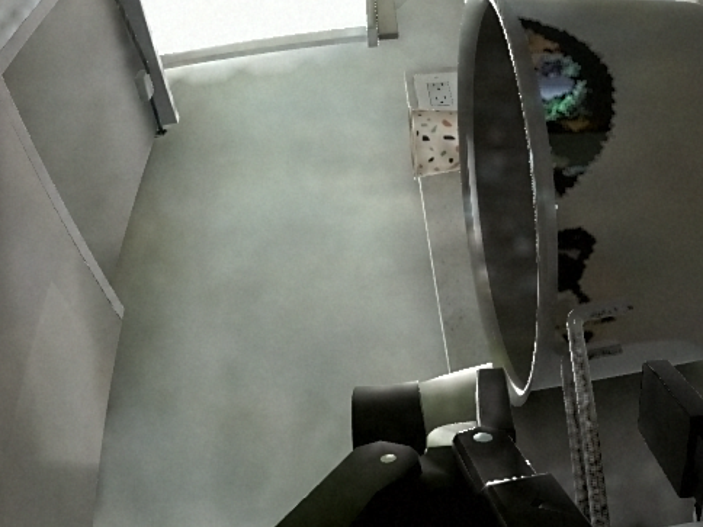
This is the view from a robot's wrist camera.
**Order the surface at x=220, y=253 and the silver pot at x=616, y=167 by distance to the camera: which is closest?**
The silver pot at x=616, y=167 is nearer.

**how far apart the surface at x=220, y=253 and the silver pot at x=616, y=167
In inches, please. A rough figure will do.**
The distance is about 28 in.

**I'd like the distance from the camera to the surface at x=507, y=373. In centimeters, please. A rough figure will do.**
I'd say 27 cm.

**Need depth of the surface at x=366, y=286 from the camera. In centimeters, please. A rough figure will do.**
The camera is 76 cm from the surface at x=366, y=286.

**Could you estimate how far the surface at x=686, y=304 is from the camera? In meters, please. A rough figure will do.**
About 0.19 m.

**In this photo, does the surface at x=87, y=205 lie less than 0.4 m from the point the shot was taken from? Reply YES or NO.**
NO

